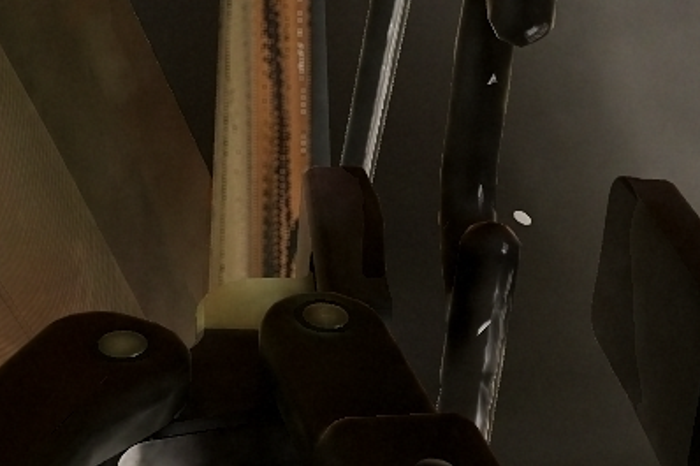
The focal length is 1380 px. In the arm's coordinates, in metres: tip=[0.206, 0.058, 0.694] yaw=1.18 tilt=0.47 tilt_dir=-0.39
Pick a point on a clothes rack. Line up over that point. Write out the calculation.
Clothes rack: at (266, 178)
Going straight down, the gripper lands: above the image
Error right in the image ≈ -0.023 m
Error up in the image ≈ -0.076 m
Image right, in the arm's axes = (cos(yaw), sin(yaw)) = (cos(1.18), sin(1.18)) = (0.381, 0.925)
Image up, in the arm's axes = (-sin(yaw), cos(yaw)) = (-0.925, 0.381)
Move = error right × image right + error up × image up = -0.023 × (0.381, 0.925) + (-0.076) × (-0.925, 0.381) = (0.062, -0.050) m
New position = tip + move = (0.206, 0.058) + (0.062, -0.050) = (0.268, 0.008) m
Distance to move = √(0.062² + (-0.050)²) = 0.080 m
Lined up before the move (within 0.02 m)? 0.080 ≥ 0.02, so no
